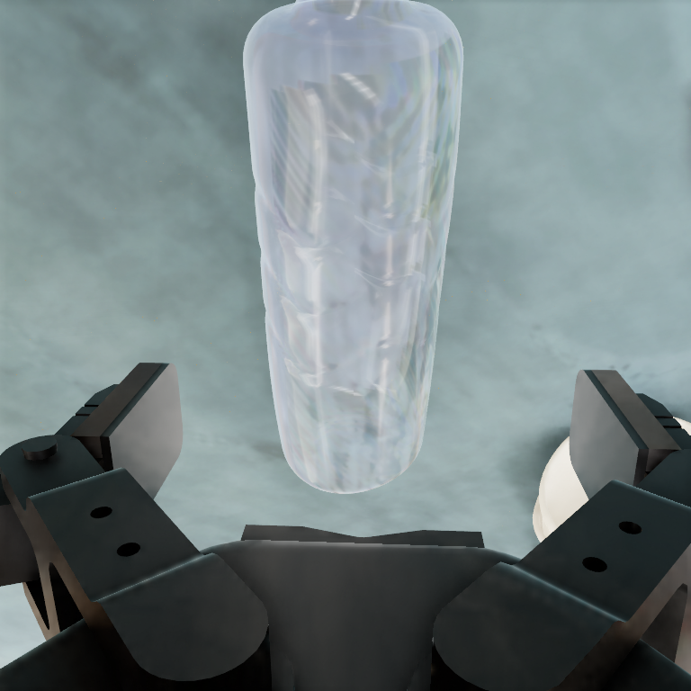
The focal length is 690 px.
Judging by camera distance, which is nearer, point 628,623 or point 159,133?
point 628,623

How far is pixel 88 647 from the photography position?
7.0 cm

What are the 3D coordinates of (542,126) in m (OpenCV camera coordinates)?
(0.061, -0.067, 0.211)

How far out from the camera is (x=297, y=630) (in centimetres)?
7.2

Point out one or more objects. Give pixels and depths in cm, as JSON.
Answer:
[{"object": "clear plastic water bottle", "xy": [330, 174], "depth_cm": 16.4}]

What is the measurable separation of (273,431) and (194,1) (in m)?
0.17

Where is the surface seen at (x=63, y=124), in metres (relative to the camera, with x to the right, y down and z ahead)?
(-0.090, -0.070, 0.218)

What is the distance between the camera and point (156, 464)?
5.38 inches

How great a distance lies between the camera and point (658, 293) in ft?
0.82

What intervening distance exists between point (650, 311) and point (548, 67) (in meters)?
0.10

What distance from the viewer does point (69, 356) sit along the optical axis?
0.924ft

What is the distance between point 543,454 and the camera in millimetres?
307

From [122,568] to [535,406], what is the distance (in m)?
0.24

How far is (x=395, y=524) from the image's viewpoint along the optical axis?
0.34 m

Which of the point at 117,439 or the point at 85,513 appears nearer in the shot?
the point at 85,513

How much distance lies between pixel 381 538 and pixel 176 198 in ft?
0.57

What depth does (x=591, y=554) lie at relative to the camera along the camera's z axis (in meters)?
0.07

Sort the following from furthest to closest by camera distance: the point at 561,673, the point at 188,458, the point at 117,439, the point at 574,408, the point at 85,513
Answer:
the point at 188,458 > the point at 574,408 > the point at 117,439 > the point at 85,513 > the point at 561,673
